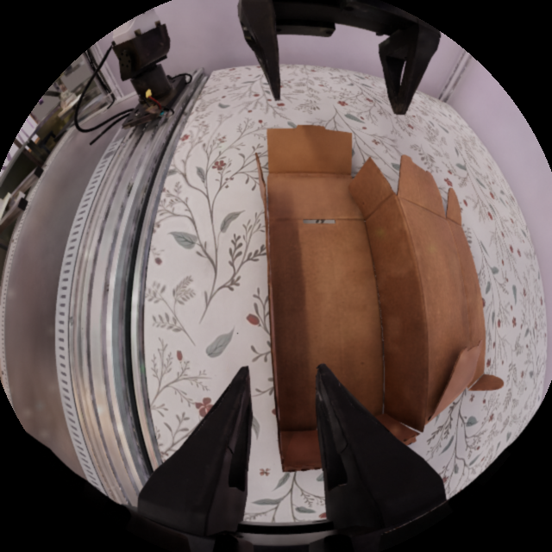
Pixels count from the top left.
Depth of the brown cardboard box @ x=401, y=227 from the viewer?
Answer:
4.9 in
What's the distance from my viewpoint to point x=219, y=171?
Answer:
7.6 in
Distance of point x=153, y=257 from the lens?
Answer:
6.6 in
